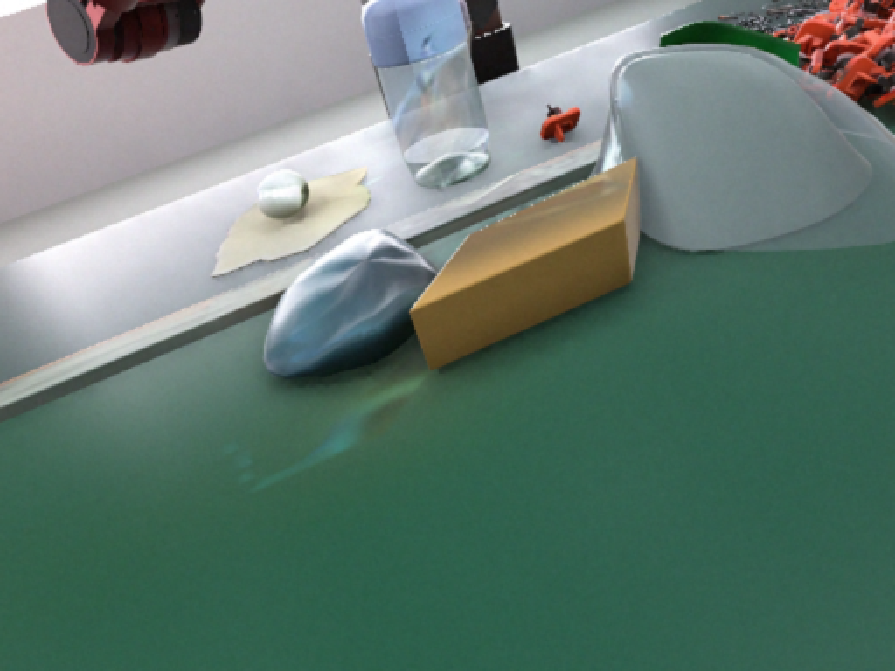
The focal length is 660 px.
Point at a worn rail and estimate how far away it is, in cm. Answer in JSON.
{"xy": [67, 376], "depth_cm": 46.3}
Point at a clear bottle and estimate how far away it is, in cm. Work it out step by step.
Location: (453, 107)
Edges: (423, 59), (456, 183)
Size in the image = sqrt((456 - 423)^2 + (183 - 59)^2) = 128 px
Actual size: about 10.1 cm
Distance from the camera = focal length * actual size / size in the image = 660 * 10.1 / 128 = 52.1 cm
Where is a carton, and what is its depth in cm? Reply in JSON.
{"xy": [546, 269], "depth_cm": 36.4}
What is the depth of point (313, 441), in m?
0.351
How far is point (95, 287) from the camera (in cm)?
59.0
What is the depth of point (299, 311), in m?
0.416
